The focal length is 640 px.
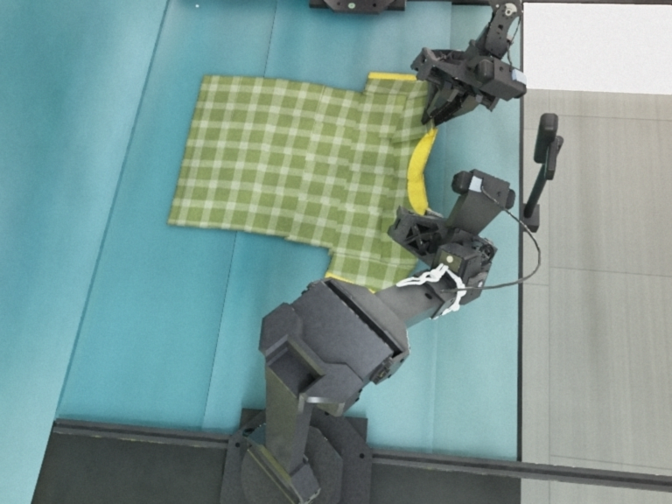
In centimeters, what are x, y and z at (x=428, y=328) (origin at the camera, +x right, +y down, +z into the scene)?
(14.1, 11.7, 98.2)

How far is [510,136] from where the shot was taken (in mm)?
1099

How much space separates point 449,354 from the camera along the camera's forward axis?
3.161ft

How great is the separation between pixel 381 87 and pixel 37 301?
666 mm

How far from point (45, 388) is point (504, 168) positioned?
0.804 meters

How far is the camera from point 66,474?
954 millimetres

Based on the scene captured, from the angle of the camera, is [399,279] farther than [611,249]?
No

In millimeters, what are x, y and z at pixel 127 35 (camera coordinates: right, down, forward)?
(-374, -388, 1151)

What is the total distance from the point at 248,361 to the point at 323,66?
0.563m

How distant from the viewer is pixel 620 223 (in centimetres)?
179.9

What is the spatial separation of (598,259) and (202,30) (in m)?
1.194

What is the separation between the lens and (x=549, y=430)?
1.605 meters

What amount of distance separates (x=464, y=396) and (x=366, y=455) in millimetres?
169

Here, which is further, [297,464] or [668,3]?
[668,3]

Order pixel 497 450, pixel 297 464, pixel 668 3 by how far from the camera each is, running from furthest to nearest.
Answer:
1. pixel 668 3
2. pixel 497 450
3. pixel 297 464

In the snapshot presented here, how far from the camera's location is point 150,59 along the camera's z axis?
1212 mm

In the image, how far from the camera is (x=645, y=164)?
1.863 meters

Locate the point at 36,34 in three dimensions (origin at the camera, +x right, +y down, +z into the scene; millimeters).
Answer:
(-419, -304, 898)

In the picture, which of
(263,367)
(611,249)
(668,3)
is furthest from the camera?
(611,249)

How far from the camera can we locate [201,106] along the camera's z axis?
1.179 meters

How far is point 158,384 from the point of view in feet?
3.240

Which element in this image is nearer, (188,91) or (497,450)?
(497,450)

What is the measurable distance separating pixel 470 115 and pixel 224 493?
28.77 inches
